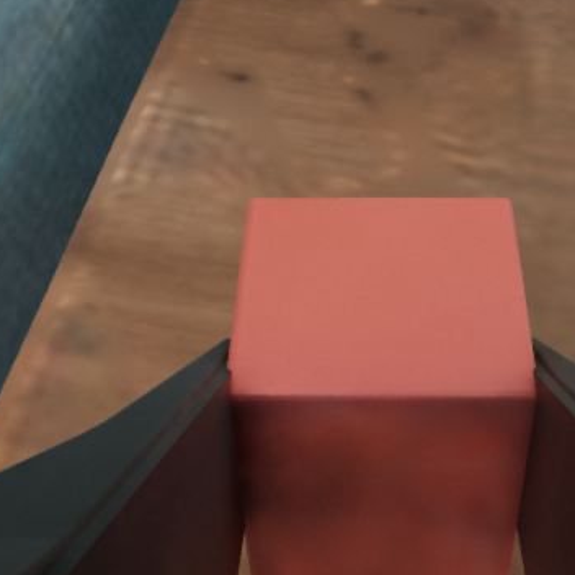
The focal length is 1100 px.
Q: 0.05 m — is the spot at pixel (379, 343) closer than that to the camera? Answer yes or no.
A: No
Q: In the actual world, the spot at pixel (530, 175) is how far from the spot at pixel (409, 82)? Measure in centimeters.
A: Around 3.9 cm, point to point.
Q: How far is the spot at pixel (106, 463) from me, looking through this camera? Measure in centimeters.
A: Depth: 7.3 cm.
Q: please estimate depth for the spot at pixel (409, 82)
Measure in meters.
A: 0.256 m or so.
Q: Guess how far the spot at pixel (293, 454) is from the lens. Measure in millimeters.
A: About 108 mm.
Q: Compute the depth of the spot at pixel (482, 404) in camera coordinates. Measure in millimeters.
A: That's 101 mm.
